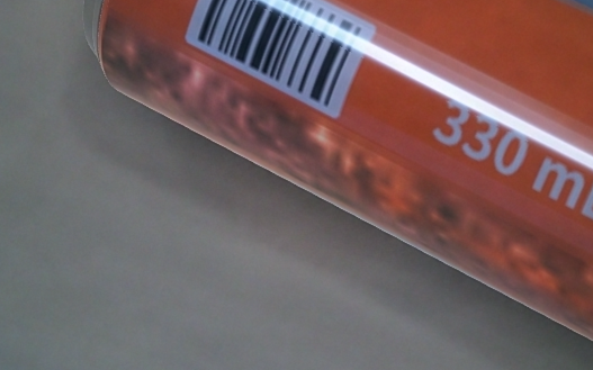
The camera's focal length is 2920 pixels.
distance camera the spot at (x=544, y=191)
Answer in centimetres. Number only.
49.3
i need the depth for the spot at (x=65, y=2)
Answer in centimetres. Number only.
57.8
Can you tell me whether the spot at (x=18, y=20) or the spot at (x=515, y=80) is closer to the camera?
spot at (x=515, y=80)
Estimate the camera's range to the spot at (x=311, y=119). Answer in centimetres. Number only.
51.0
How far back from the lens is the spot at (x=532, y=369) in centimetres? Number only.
53.6
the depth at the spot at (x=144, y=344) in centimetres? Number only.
54.8
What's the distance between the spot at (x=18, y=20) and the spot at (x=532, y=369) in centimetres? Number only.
12.6
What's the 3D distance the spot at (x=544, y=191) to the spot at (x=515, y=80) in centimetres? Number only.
2.0
